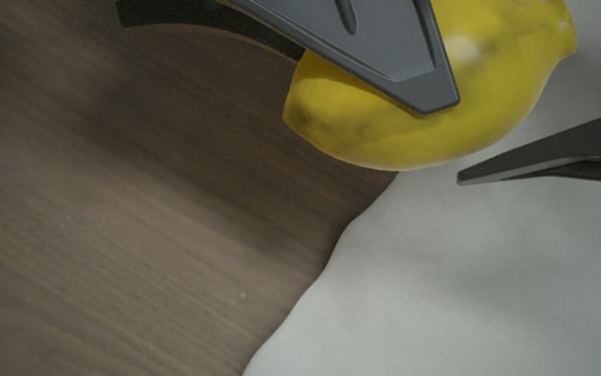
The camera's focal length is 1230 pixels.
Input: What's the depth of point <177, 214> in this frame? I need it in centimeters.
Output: 53.8
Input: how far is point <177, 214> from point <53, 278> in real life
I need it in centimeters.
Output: 6.1
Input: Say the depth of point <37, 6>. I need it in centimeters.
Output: 57.0
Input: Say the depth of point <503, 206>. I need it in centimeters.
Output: 51.7
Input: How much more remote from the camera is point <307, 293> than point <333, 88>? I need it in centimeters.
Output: 14.7
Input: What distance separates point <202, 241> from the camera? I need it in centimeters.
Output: 53.4
